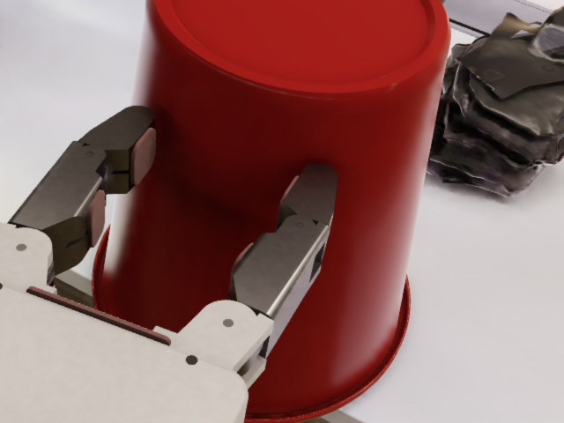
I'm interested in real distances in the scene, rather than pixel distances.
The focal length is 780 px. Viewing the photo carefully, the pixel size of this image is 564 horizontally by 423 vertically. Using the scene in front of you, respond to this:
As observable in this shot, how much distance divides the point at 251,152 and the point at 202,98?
4.4cm

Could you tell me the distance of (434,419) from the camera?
2.164ft

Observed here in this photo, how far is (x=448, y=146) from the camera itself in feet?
2.763

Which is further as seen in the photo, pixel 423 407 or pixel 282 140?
pixel 423 407

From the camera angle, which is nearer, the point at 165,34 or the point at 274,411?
the point at 165,34

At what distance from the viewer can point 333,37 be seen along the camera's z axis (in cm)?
48.7

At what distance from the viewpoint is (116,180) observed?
0.458 m

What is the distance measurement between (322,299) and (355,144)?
0.136 m

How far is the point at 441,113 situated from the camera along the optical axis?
854 millimetres

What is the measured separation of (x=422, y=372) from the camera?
69.0 centimetres

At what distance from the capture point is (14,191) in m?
0.769

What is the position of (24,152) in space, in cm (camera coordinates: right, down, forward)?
(-26.7, -6.1, 80.6)

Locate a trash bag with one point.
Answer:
[521, 92]

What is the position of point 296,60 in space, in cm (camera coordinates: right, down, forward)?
(0.9, -9.1, 46.6)

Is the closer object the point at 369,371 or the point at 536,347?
the point at 369,371

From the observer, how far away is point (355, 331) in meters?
0.605

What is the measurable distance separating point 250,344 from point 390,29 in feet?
0.817

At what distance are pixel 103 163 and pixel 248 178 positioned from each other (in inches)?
3.60
